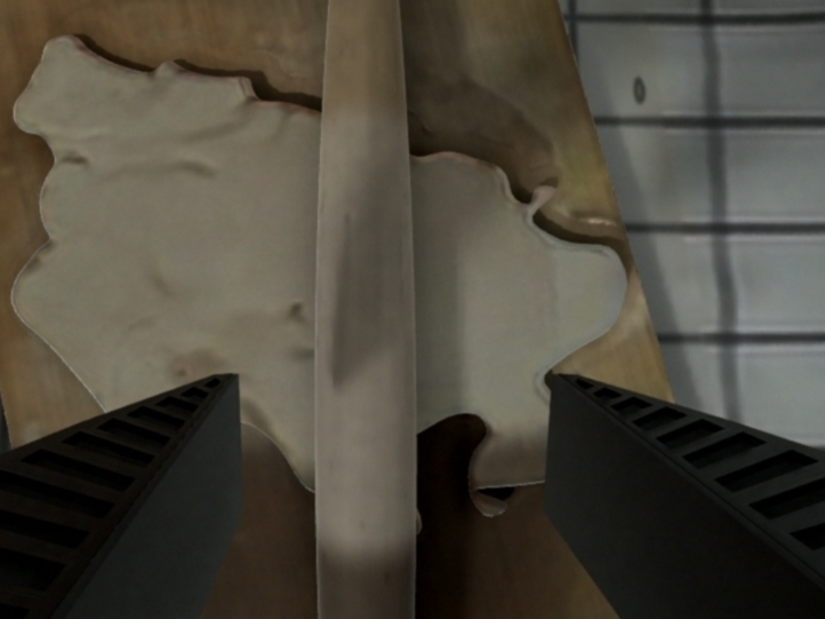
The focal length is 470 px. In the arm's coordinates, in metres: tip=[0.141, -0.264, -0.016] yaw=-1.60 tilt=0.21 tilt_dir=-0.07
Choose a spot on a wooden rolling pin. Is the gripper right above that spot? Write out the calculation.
Wooden rolling pin: at (360, 155)
Spot straight below the gripper: (384, 415)
Gap right in the image ≈ -0.006 m
Gap up in the image ≈ 0.062 m
Image right, in the arm's axes = (cos(yaw), sin(yaw)) = (cos(-1.60), sin(-1.60)) = (-0.029, -1.000)
Image up, in the arm's axes = (-sin(yaw), cos(yaw)) = (1.000, -0.029)
Move = gap right * image right + gap up * image up = -0.006 * (-0.029, -1.000) + 0.062 * (1.000, -0.029) = (0.062, 0.004) m
Target = tip + move = (0.141, -0.264) + (0.062, 0.004) = (0.203, -0.260) m
Distance to move = sqrt(0.062^2 + 0.004^2) = 0.062 m
Lined up (within 0.02 m)? 0.062 >= 0.02, so no
